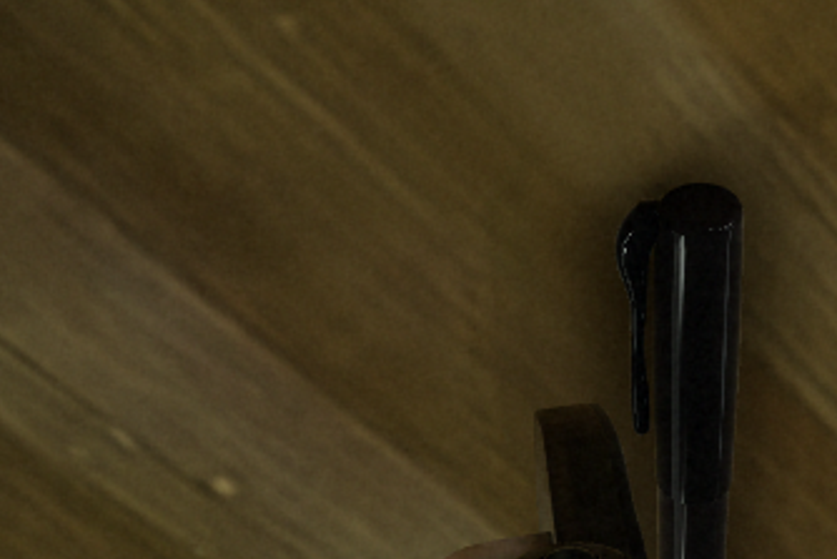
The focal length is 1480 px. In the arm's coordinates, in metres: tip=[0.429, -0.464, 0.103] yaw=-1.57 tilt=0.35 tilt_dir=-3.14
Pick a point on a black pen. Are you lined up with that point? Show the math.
Black pen: pixel (705, 557)
Spot straight below the gripper: (695, 267)
Offset right in the image ≈ 0.004 m
Offset up in the image ≈ -0.058 m
Image right, in the arm's axes = (cos(yaw), sin(yaw)) = (cos(-1.57), sin(-1.57)) = (0.001, -1.000)
Image up, in the arm's axes = (-sin(yaw), cos(yaw)) = (1.000, 0.001)
Move = offset right × image right + offset up × image up = 0.004 × (0.001, -1.000) + (-0.058) × (1.000, 0.001) = (-0.058, -0.004) m
Target = tip + move = (0.429, -0.464) + (-0.058, -0.004) = (0.371, -0.468) m
Length of the move = √((-0.058)² + (-0.004)²) = 0.058 m
Lined up (within 0.02 m)? 0.058 ≥ 0.02, so no
